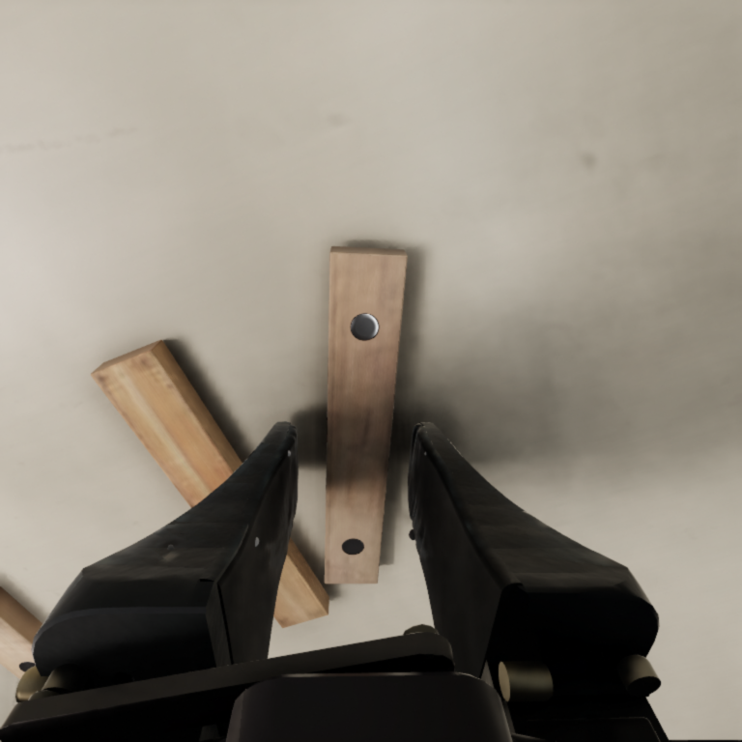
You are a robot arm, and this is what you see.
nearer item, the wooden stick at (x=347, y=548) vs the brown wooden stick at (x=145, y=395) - The brown wooden stick
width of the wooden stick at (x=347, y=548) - 0.7 inches
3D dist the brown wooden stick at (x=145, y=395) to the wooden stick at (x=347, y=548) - 3.0 inches
